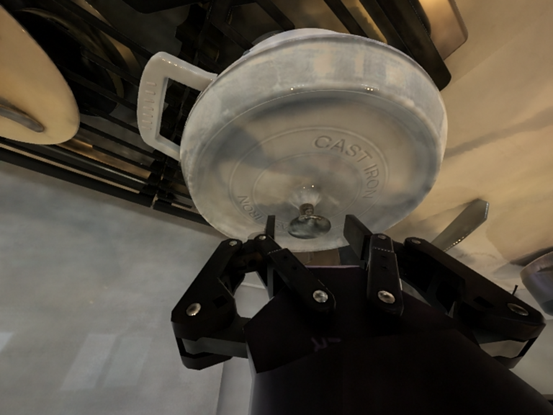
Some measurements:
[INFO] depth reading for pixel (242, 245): 11.4 cm
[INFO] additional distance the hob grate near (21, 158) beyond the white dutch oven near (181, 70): 18.7 cm
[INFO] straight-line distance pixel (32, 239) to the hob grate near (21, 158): 13.6 cm
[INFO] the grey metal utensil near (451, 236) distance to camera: 44.7 cm
